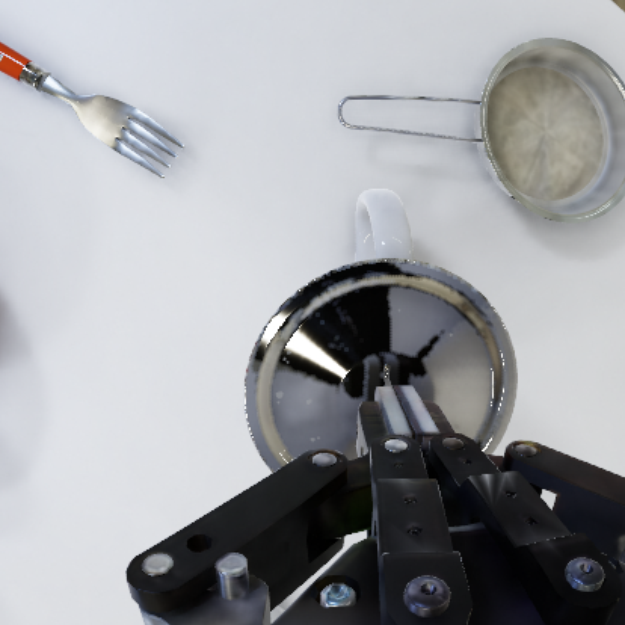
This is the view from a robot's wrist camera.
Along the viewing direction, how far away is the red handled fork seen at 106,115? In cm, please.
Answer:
24.9cm
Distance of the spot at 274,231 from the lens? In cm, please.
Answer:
26.9cm
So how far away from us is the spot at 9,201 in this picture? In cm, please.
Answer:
26.0cm
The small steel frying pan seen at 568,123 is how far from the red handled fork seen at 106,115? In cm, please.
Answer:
25.7cm
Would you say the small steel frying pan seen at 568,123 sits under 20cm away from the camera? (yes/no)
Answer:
No
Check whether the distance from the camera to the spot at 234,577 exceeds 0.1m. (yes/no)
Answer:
No
